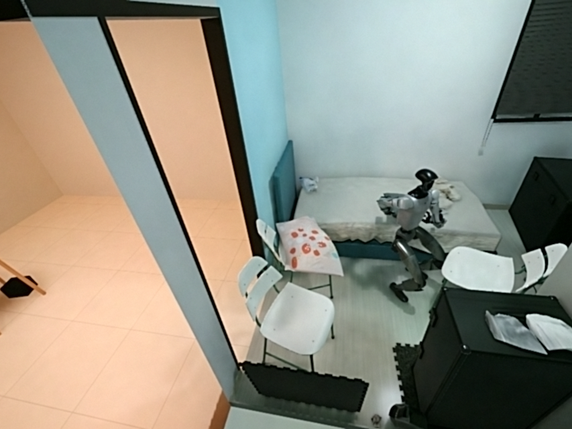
Which object has the greater depth, the large black box near 564,179 or the pink patterned pillow near 323,259?
[A] the large black box
[B] the pink patterned pillow
[A] the large black box
Who's farther from the camera here, the chair near 270,243 or the leaning foam mat near 353,391?
[A] the leaning foam mat
[B] the chair
[B] the chair
So how far away from us is pixel 345,27 in this picture?
[A] 1.5 m
[B] 2.4 m
[C] 0.9 m
[B] 2.4 m
Is pixel 510,157 more in the foreground than pixel 266,119?
[A] Yes
[B] No
[B] No
Work out how far pixel 344,9 is from the camera's viewpoint.
[A] 1.1 m
[B] 2.3 m
[B] 2.3 m
What's the distance to pixel 490,153 from the camera position?
[A] 2.8 m
[B] 4.7 m
[C] 7.9 m
[A] 2.8 m
In this image, is pixel 197,364 over 4.9 m away from the camera?
[A] No
[B] Yes
[A] No
Please determine how far apart the pink patterned pillow near 323,259 and the leaning foam mat near 353,391 are.
[A] 0.9 m
[B] 1.8 m
[C] 3.8 m
[A] 0.9 m
